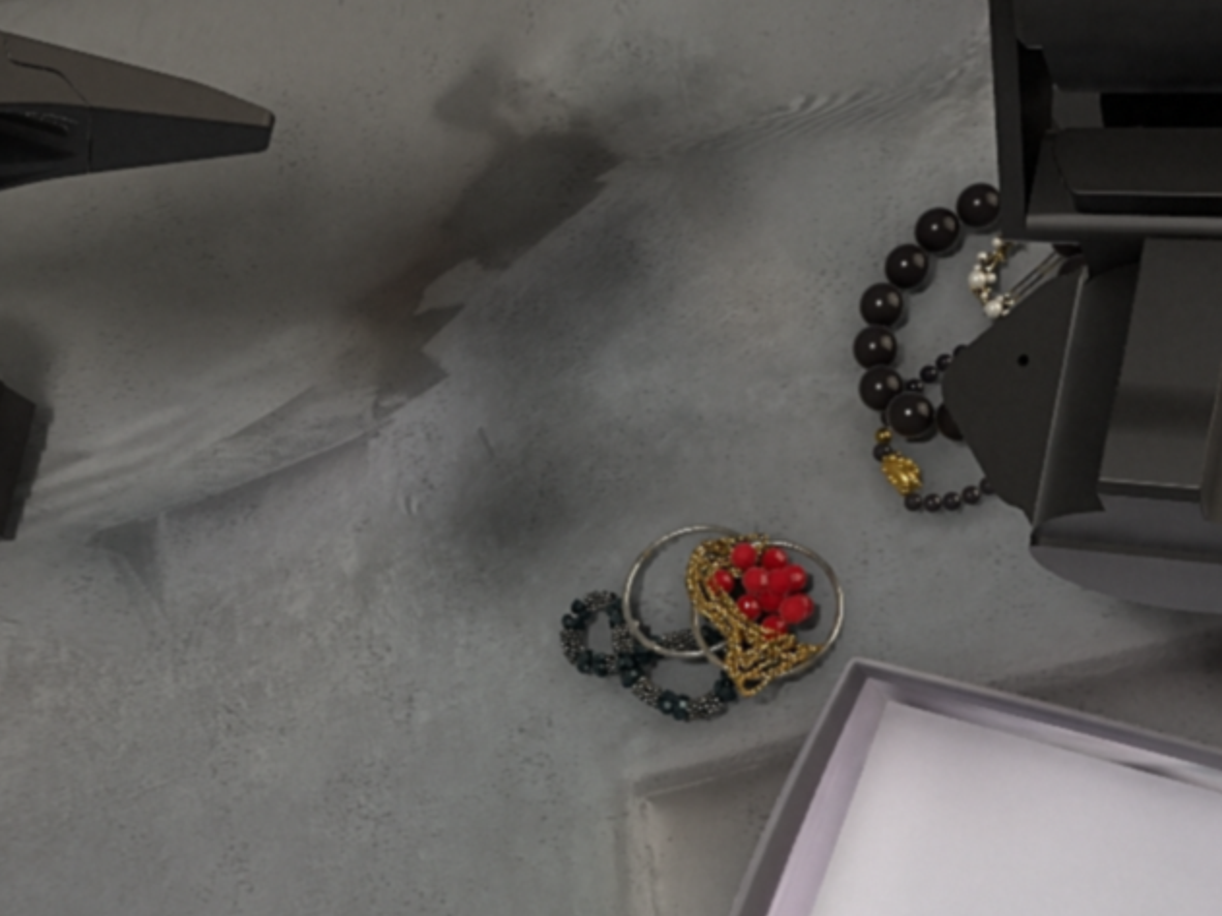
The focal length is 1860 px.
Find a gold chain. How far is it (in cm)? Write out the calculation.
Location: (777, 578)
Endpoints: (714, 625), (805, 578)
Size in the image = sqrt((805 - 714)^2 + (625 - 578)^2) = 102 px
Physical size: about 3.3 cm
Depth = focal length * physical size / size in the image = 1860 * 3.3 / 102 = 60.2 cm
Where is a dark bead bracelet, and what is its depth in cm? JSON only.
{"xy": [636, 678], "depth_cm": 62.2}
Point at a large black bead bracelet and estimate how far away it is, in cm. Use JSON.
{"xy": [942, 223], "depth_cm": 62.4}
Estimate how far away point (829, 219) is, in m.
0.66
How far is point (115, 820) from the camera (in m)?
0.69
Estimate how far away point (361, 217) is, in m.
0.77
